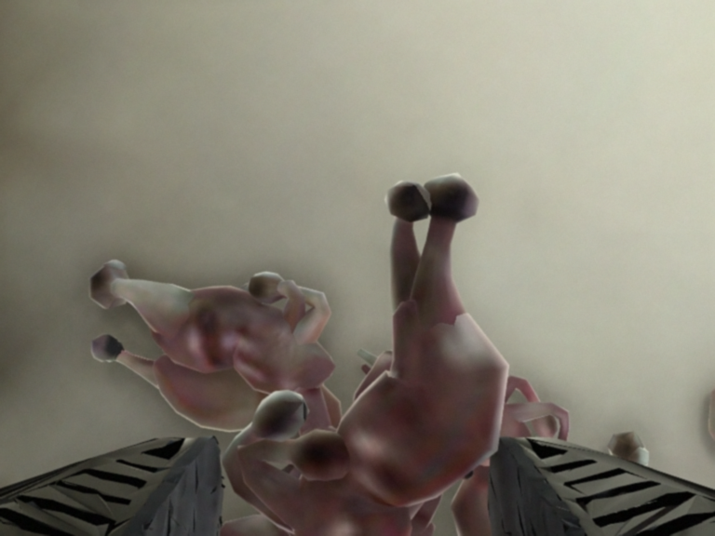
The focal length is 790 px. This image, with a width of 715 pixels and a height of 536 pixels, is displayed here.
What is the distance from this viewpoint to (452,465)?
70mm

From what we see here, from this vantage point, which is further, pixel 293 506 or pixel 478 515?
pixel 478 515

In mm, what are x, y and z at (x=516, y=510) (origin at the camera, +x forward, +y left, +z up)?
(67, -13, -21)

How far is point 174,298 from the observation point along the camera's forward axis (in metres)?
0.129

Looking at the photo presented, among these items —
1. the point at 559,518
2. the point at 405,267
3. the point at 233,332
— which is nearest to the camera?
the point at 559,518

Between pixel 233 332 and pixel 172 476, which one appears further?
pixel 233 332

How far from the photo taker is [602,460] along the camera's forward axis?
0.219 feet

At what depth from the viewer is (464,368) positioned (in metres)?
0.070

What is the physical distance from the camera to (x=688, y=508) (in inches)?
2.19

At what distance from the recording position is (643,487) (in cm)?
6.1

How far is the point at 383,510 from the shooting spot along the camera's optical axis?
0.072m

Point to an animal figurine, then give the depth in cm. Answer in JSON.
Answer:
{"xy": [455, 371], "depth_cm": 7.0}

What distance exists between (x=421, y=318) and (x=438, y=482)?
0.015 meters

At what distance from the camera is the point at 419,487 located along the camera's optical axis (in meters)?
0.071

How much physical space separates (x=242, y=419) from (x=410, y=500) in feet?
0.220

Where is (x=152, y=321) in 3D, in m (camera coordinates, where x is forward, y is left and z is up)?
(0.129, 0.033, -0.009)
